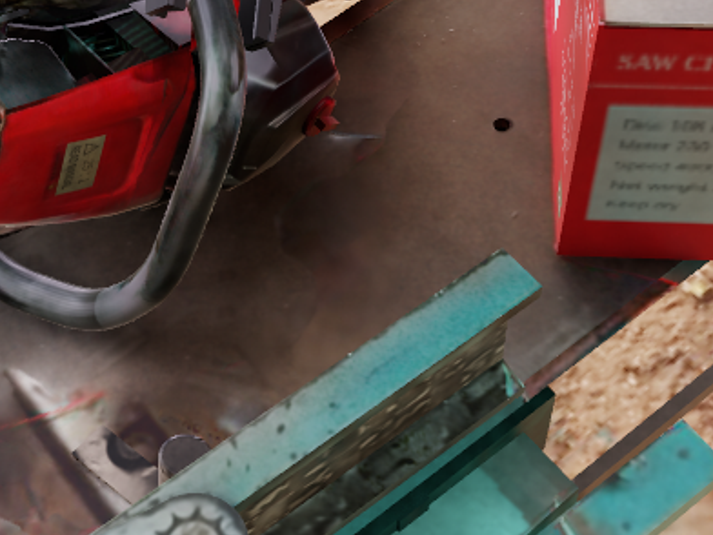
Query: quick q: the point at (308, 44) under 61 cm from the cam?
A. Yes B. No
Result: B. No
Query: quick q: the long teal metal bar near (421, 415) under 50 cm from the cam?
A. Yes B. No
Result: B. No
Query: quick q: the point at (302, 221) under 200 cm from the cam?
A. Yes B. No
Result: A. Yes
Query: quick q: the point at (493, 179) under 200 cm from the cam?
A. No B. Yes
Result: B. Yes
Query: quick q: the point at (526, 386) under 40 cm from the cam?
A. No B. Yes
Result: A. No
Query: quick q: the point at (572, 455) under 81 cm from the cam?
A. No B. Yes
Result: A. No
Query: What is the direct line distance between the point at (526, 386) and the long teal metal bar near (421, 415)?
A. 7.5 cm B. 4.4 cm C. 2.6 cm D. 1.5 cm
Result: A. 7.5 cm
